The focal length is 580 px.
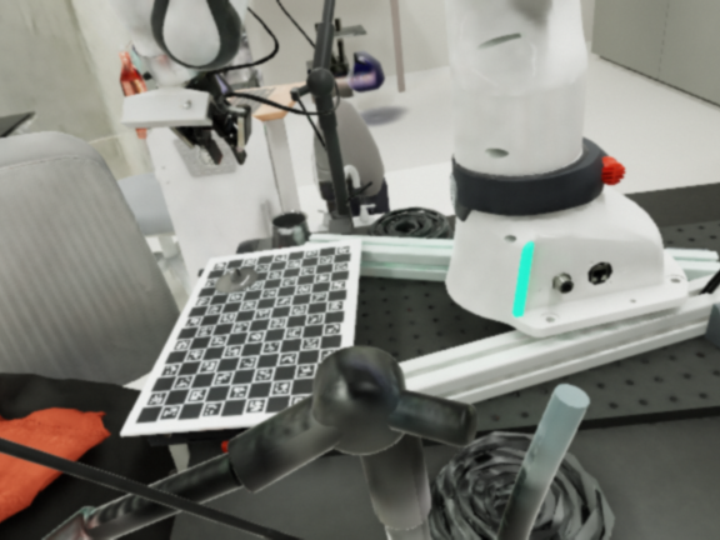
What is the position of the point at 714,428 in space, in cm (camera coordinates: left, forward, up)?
(-29.6, 50.8, -13.3)

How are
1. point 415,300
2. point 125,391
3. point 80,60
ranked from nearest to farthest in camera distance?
point 415,300, point 125,391, point 80,60

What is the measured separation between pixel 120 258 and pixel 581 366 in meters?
0.640

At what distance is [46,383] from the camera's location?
73.3 cm

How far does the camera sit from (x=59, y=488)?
625mm

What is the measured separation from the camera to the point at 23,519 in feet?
1.951

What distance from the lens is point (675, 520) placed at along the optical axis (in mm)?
440

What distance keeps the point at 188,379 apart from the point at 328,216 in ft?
3.390

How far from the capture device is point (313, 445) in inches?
9.59

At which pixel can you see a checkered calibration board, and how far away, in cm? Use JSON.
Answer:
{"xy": [265, 341], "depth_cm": 57.6}

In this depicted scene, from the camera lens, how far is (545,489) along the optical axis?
0.266 metres

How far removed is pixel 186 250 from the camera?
4.376 feet

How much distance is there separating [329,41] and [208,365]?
0.489 metres

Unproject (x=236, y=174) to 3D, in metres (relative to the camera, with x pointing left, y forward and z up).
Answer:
(0.268, 1.242, 0.207)

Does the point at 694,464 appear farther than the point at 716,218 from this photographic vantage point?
No

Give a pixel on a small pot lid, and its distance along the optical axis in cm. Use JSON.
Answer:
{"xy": [230, 286], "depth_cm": 67.6}

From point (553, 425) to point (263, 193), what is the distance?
3.564ft

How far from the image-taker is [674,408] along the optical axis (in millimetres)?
514

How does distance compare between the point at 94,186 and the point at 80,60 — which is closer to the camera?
the point at 94,186
